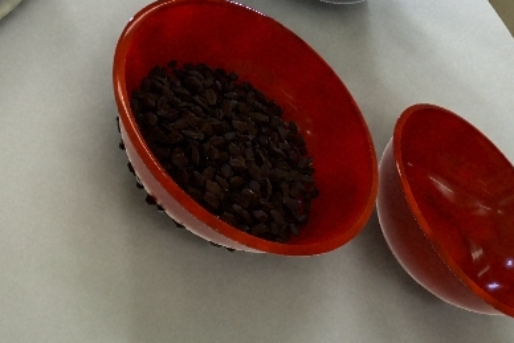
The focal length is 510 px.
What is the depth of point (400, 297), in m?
0.342
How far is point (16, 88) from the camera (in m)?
0.259
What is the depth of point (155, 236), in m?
0.260
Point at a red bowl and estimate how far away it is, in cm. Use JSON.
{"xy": [334, 107], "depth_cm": 33.5}
